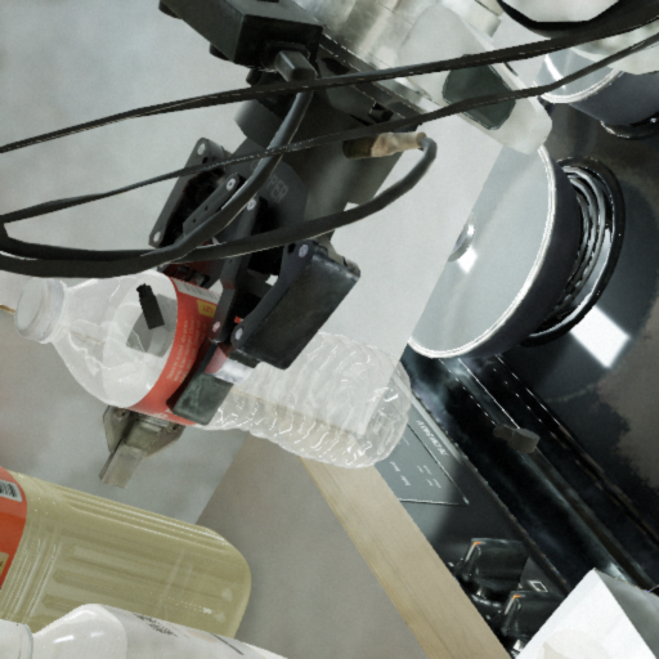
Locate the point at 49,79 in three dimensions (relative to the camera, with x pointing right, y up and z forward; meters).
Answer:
(-0.144, 0.128, 0.830)

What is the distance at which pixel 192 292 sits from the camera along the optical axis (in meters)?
0.738

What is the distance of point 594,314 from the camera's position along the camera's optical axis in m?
1.676

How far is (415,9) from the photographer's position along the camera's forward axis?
26.79 inches

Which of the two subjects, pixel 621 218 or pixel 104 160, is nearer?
pixel 104 160

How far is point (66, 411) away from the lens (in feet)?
2.991

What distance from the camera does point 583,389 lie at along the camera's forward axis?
165.3 cm

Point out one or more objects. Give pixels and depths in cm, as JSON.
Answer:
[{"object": "pan", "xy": [532, 312], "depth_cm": 167.3}]

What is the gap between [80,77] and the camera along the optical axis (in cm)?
83.7

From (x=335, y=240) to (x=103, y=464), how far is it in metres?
0.187

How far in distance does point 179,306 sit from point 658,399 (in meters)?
0.924

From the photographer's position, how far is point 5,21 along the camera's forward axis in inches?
31.94

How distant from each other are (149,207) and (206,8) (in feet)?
0.805

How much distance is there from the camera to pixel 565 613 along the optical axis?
1036 mm

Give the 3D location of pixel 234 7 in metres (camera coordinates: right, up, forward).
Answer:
(-0.036, 0.124, 0.621)

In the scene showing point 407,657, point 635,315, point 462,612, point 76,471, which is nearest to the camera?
point 407,657

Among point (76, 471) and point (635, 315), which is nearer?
point (76, 471)
